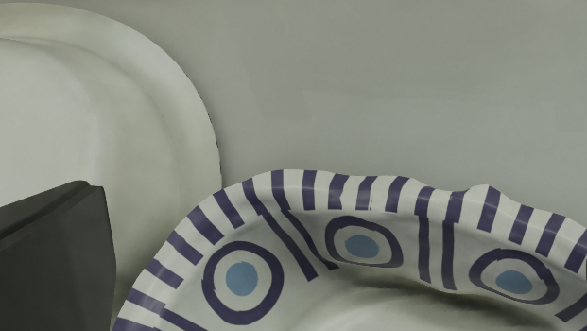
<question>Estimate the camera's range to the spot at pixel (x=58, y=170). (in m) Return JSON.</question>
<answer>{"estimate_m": 0.374}</answer>
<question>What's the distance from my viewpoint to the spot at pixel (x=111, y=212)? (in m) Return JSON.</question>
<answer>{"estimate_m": 0.377}</answer>
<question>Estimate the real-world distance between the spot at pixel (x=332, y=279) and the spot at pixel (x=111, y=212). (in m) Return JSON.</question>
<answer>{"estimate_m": 0.066}</answer>
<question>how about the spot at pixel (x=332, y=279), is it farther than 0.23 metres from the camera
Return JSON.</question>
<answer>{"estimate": true}</answer>
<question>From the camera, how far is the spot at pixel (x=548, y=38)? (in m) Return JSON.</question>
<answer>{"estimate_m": 0.410}</answer>
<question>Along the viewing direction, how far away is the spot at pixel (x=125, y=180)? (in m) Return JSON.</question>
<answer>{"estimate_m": 0.384}</answer>
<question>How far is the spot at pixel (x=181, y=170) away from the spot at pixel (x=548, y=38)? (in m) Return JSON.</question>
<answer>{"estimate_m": 0.122}</answer>
